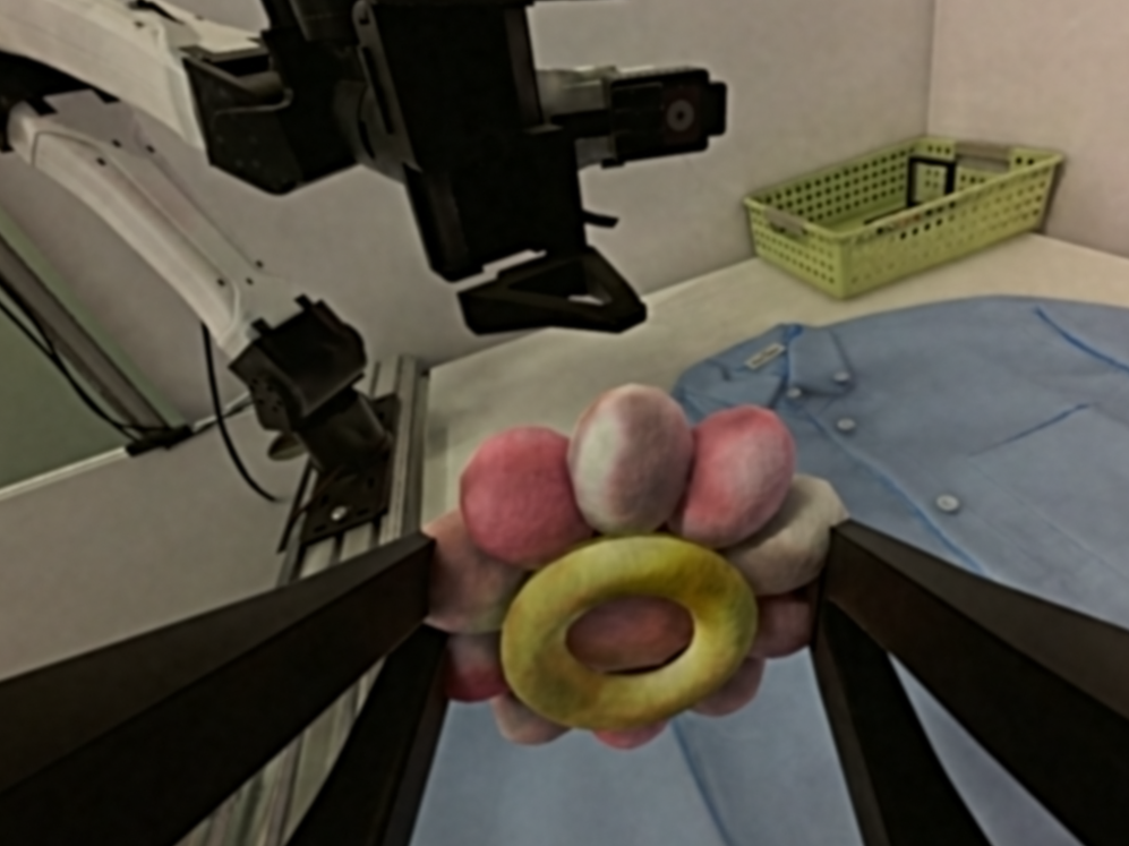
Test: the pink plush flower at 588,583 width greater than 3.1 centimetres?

yes

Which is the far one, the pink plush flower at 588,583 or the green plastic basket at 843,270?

the green plastic basket

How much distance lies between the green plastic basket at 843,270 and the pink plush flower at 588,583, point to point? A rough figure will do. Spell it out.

fifty-six centimetres

